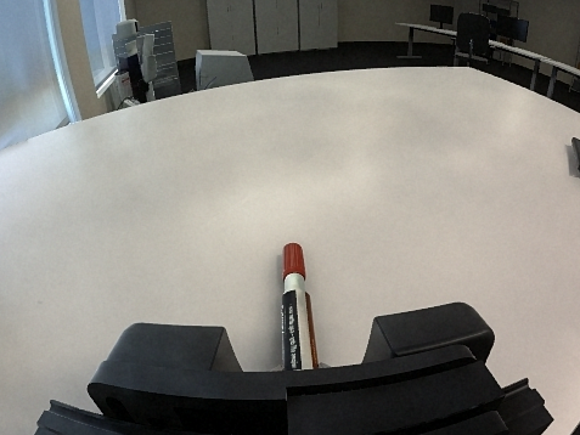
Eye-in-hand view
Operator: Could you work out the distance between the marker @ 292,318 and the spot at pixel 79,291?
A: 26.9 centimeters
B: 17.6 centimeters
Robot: B: 17.6 centimeters
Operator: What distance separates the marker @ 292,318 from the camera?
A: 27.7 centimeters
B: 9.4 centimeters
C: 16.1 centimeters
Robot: C: 16.1 centimeters
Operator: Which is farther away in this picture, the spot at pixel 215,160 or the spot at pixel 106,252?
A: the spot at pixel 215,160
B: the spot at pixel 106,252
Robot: A: the spot at pixel 215,160
